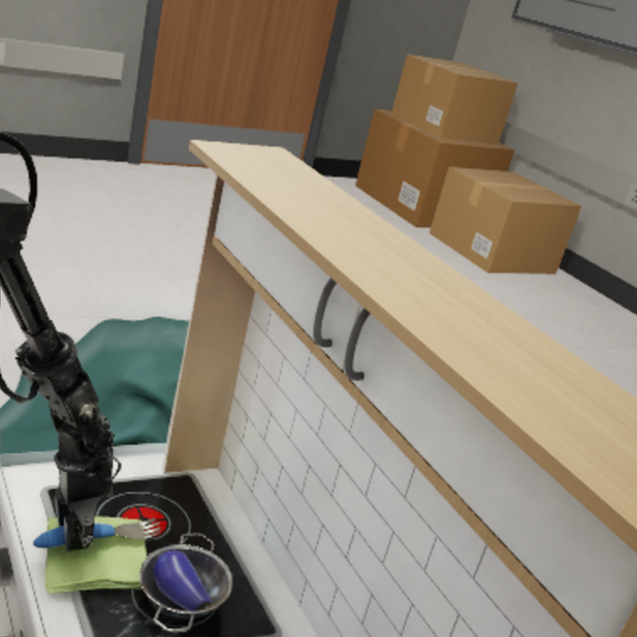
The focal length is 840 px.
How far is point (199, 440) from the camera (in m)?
1.046
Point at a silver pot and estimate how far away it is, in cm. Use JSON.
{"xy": [204, 567], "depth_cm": 88.3}
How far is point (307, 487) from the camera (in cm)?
86.9
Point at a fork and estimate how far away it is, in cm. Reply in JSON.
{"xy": [135, 528], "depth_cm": 91.2}
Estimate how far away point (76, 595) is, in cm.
83.5
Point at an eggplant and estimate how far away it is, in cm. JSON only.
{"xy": [179, 588], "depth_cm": 82.9}
